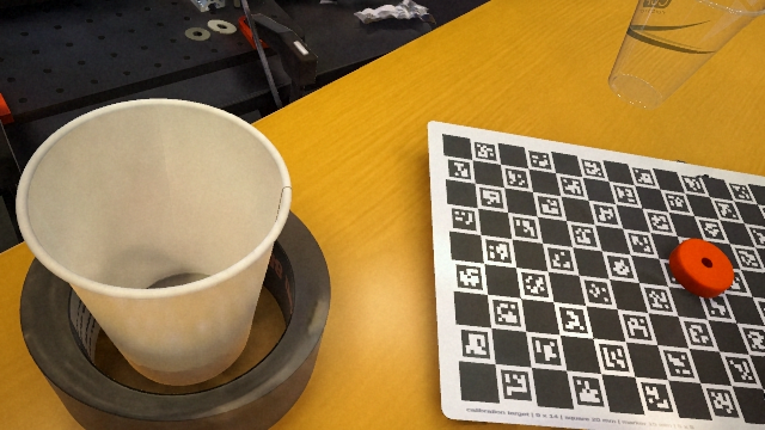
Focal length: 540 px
Prompt: Could you tell me the width of the white cup at (179, 173) (metres)? Just the number.
Response: 0.086

Prompt: Hey, which is nearer the camera, the orange disc or the white cup at (179, 173)?
Response: white cup

